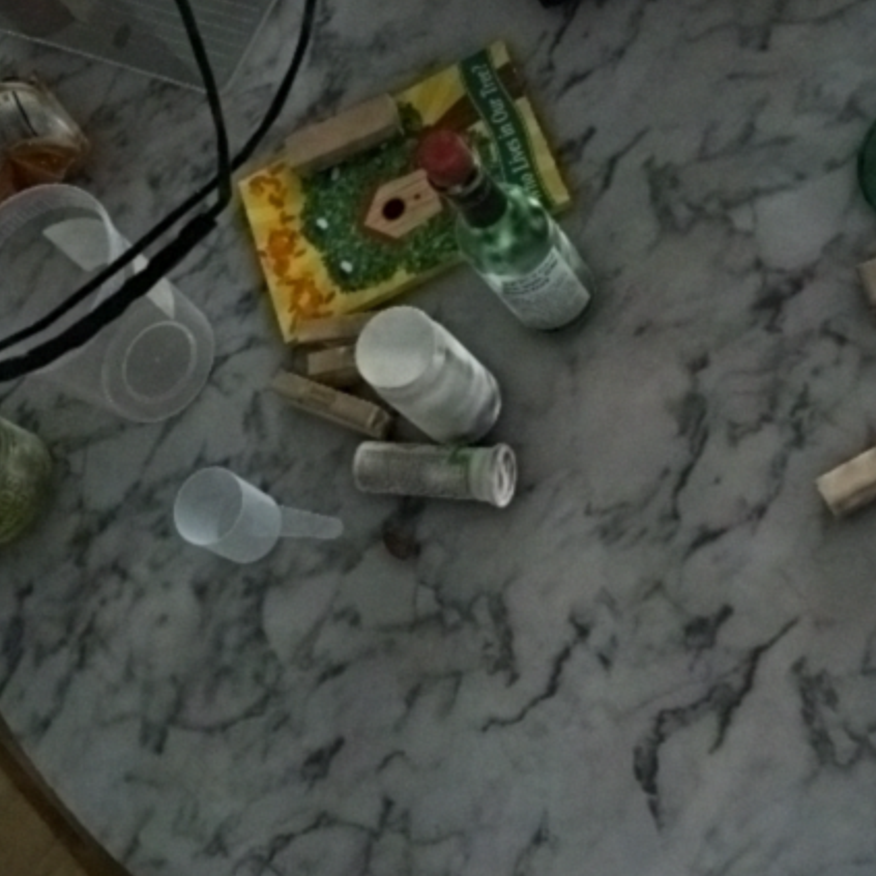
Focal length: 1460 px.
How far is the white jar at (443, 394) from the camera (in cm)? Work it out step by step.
Physical span ≈ 4.9 cm
Opposite edges: (418, 426), (475, 358)
Span in pixels = sqrt((475 - 418)^2 + (426 - 358)^2) = 89 px
Distance from the camera = focal length * physical span / span in pixels = 1460 * 4.9 / 89 = 80.4 cm
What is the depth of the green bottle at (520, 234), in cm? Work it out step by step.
Physical span ≈ 4.7 cm
Opposite edges: (476, 269), (548, 213)
Span in pixels = sqrt((548 - 476)^2 + (269 - 213)^2) = 91 px
Distance from the camera = focal length * physical span / span in pixels = 1460 * 4.7 / 91 = 75.4 cm
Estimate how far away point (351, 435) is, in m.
0.870
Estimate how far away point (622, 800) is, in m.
0.728
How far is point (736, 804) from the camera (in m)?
0.704
